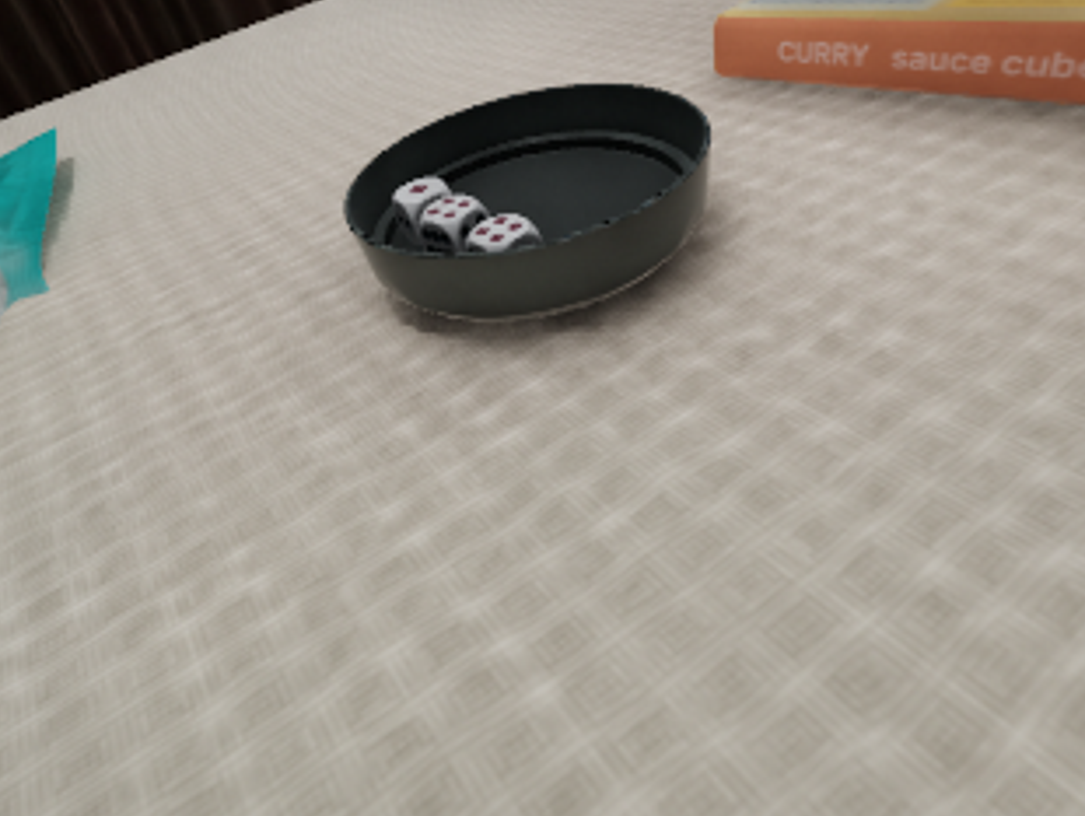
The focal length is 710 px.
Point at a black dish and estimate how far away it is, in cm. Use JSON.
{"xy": [614, 166], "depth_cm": 17.8}
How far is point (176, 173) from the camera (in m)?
0.268
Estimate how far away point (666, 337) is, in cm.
12.9
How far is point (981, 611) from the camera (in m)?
0.080
